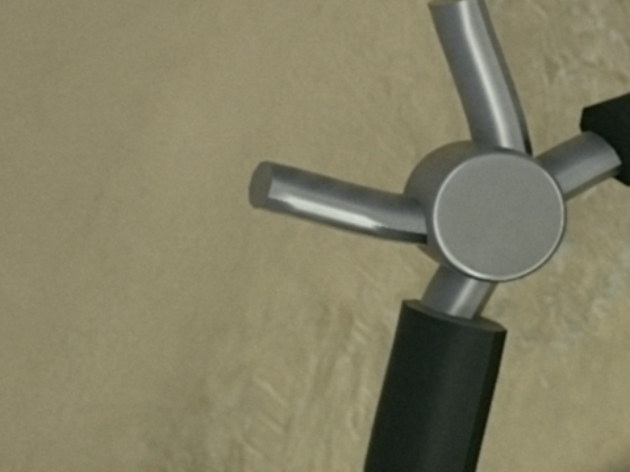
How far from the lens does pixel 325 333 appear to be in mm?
274

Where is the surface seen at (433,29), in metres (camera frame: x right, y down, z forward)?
(0.028, -0.049, 0.278)

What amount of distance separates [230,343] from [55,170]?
0.060 metres

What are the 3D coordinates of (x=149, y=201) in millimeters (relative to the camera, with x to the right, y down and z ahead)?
(-39, -8, 287)

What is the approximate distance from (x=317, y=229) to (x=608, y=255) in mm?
67

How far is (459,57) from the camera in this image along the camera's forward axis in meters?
0.134

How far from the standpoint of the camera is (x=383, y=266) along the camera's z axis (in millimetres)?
273

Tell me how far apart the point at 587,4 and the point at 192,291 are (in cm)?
11.3

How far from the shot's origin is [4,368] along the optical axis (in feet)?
0.946

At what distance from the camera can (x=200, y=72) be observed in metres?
0.289

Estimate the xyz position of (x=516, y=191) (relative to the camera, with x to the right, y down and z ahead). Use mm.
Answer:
(22, -5, 130)

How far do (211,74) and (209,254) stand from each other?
0.043 m

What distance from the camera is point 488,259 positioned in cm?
12.9

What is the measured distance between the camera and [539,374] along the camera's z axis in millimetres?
262

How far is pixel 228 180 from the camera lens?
0.284 metres

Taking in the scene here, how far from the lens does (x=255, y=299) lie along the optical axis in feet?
0.913
